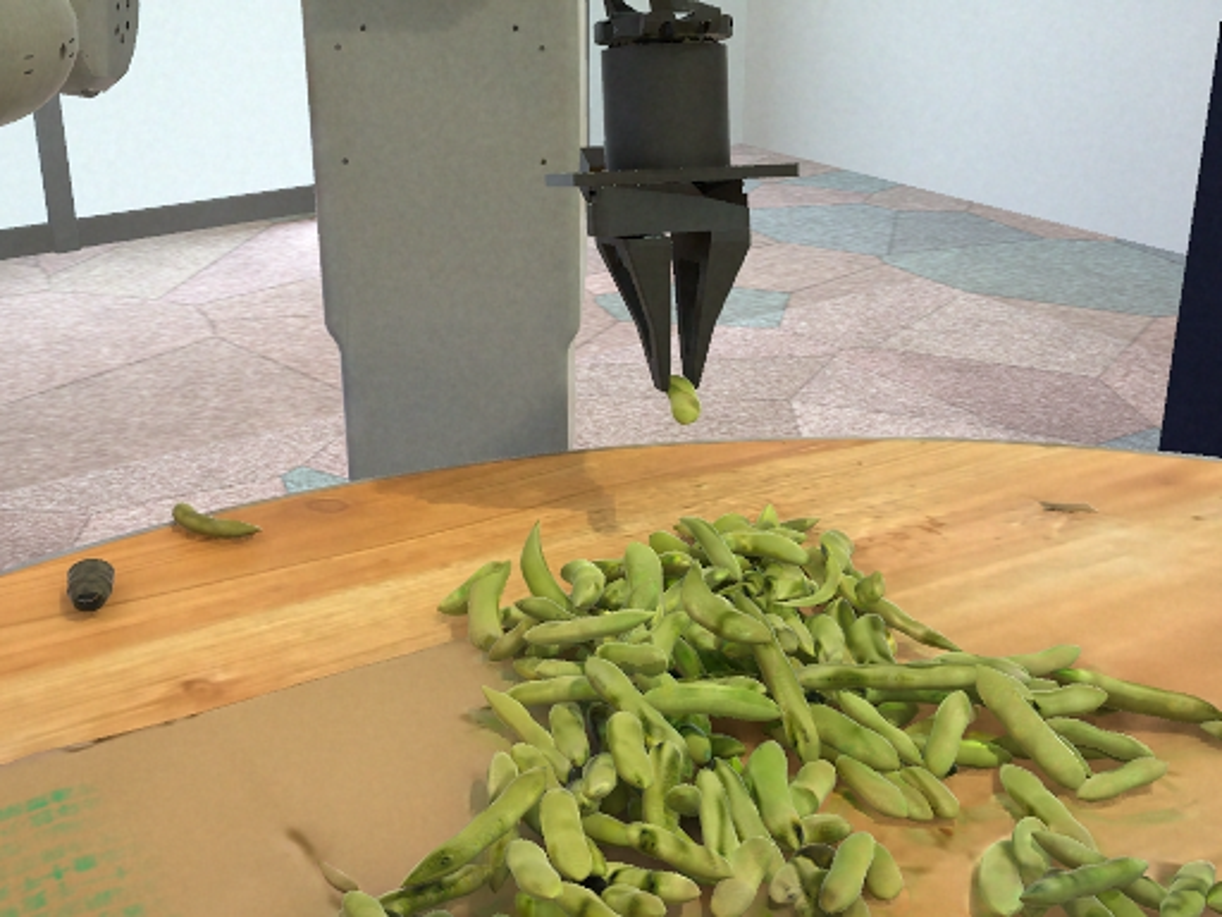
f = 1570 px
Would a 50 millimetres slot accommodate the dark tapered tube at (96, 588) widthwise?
Yes.
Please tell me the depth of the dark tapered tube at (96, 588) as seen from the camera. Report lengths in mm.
Approximately 672 millimetres.
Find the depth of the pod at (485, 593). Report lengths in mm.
Approximately 651 millimetres.
